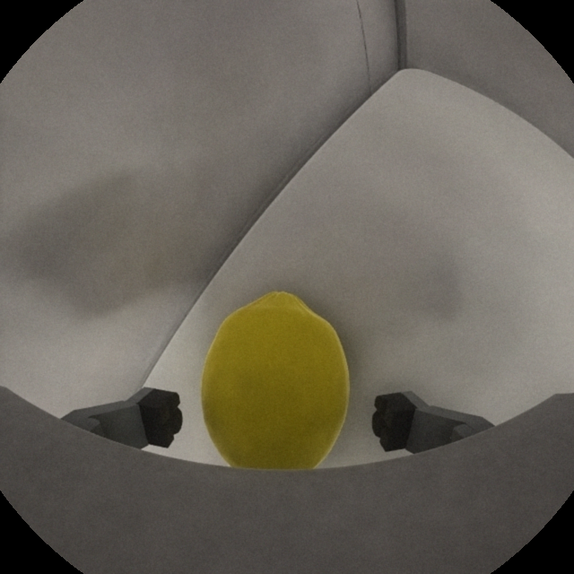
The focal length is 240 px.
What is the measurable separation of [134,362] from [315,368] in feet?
0.477

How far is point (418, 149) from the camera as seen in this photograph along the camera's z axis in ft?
0.455

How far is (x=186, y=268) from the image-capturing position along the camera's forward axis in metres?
0.149

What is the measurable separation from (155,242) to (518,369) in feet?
0.734

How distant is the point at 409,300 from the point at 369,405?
0.062 m

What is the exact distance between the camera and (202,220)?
0.451 feet

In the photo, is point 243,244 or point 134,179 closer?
point 134,179

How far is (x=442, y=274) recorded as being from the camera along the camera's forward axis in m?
0.119

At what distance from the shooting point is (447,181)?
0.128 m

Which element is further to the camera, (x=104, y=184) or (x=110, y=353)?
(x=110, y=353)

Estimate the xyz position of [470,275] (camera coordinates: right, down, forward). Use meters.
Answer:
(0.107, -0.007, 0.113)

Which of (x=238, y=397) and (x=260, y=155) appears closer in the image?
(x=238, y=397)

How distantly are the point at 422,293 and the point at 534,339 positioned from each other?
0.087m

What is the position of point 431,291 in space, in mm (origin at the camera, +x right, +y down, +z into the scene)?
(81, 2, 119)

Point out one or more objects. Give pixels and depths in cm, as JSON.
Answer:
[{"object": "yellow lemon", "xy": [268, 401], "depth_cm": 6.8}]

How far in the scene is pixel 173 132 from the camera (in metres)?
0.089

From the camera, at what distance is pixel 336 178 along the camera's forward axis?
0.151 metres

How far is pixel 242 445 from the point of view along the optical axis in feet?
0.220
